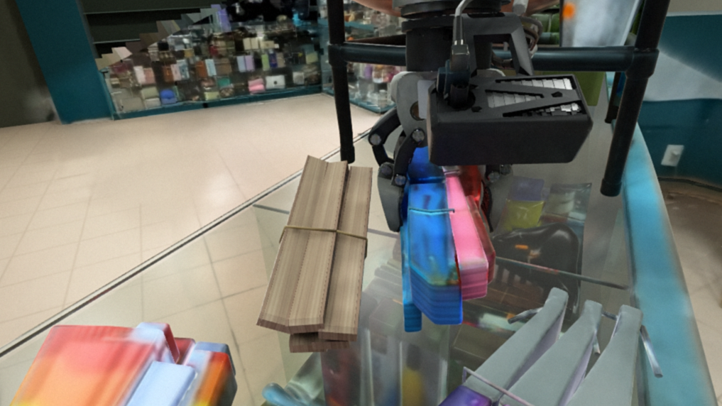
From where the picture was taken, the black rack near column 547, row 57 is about 0.38 meters away.
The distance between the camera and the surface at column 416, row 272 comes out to 0.20 meters.
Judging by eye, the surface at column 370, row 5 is 0.46 meters from the camera.
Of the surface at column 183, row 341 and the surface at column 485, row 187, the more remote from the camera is the surface at column 485, row 187.
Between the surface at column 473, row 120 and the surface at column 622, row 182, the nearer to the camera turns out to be the surface at column 473, row 120.
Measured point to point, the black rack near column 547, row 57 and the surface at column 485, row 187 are 0.17 meters apart.
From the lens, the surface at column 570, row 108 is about 0.18 meters away.
